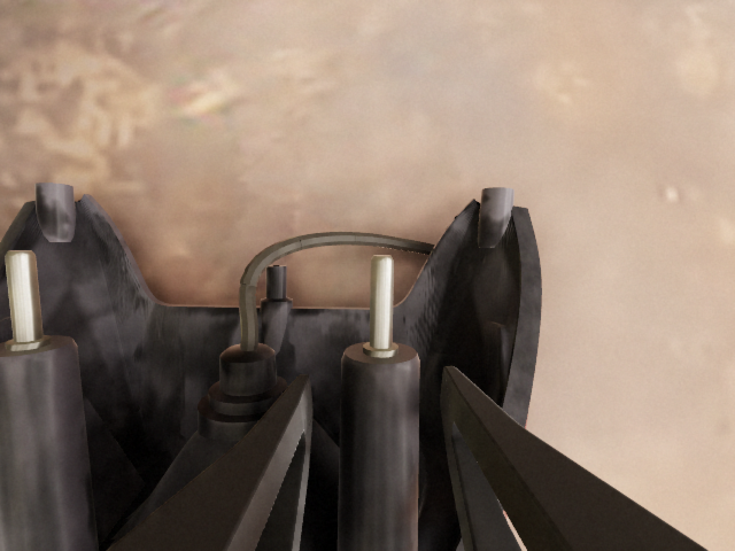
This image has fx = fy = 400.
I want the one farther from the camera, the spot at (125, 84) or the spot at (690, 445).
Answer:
My answer is the spot at (125, 84).
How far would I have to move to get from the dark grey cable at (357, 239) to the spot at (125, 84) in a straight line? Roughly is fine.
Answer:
roughly 16 cm
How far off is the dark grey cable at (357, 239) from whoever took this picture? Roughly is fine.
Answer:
The depth is 16 cm.
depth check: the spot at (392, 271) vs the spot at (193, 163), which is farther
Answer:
The spot at (193, 163) lies farther out.
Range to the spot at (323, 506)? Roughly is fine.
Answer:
It's roughly 13 cm from the lens.
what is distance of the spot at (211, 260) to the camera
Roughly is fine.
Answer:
About 19 cm from the camera.
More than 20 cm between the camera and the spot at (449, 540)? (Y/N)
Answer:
N
